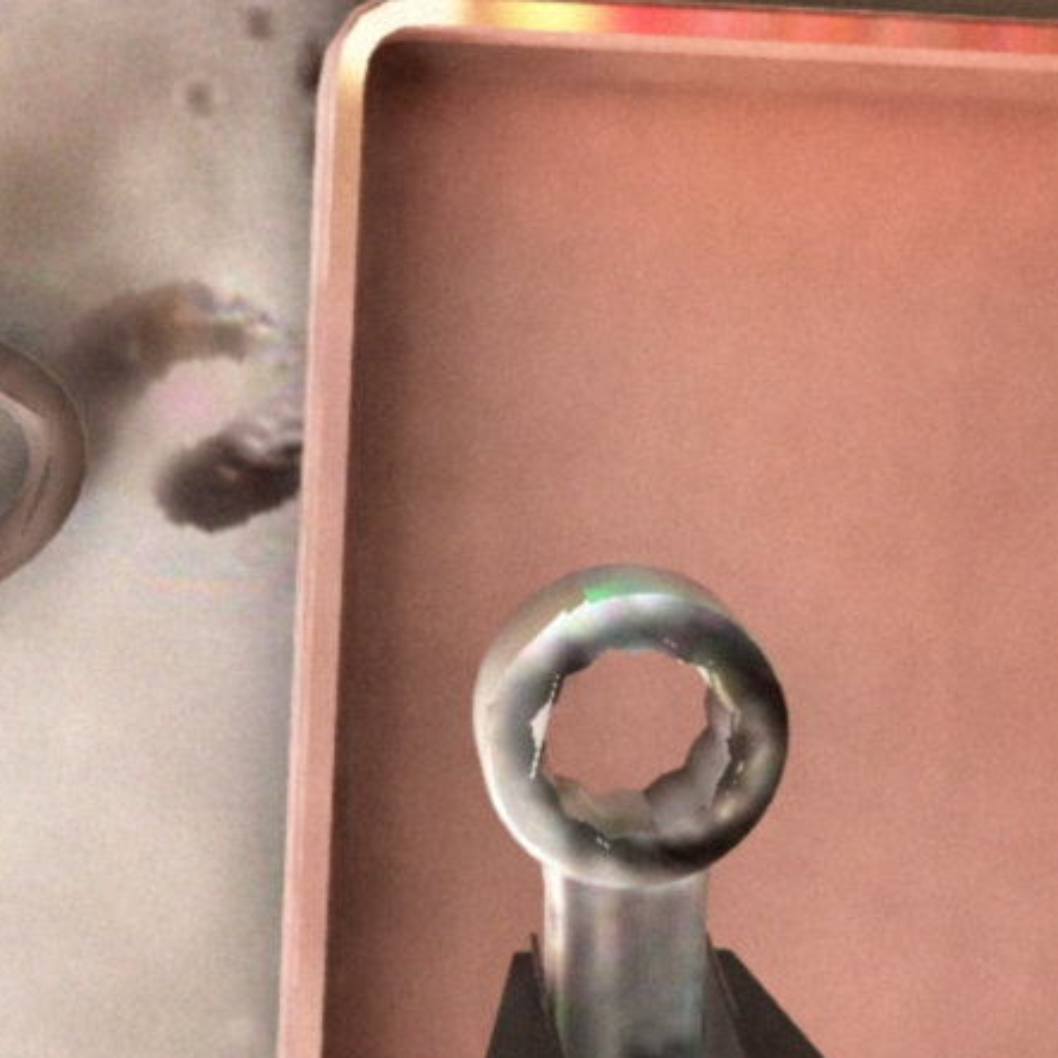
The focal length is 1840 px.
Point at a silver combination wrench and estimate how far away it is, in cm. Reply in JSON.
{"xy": [643, 901], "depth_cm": 11.0}
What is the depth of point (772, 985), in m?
0.18
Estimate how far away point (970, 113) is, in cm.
17.0
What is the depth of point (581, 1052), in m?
0.11
